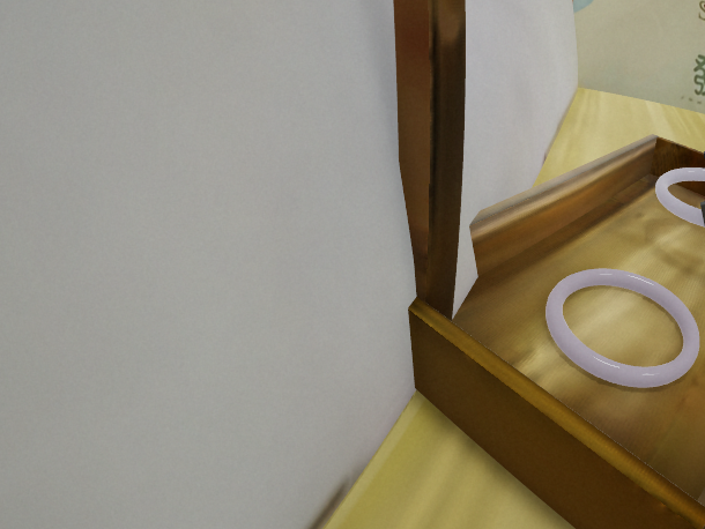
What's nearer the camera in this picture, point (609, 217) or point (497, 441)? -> point (497, 441)
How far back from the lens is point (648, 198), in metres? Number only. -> 0.269
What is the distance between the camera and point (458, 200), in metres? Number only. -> 0.133
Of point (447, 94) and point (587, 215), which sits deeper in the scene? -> point (587, 215)
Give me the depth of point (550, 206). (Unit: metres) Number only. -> 0.222
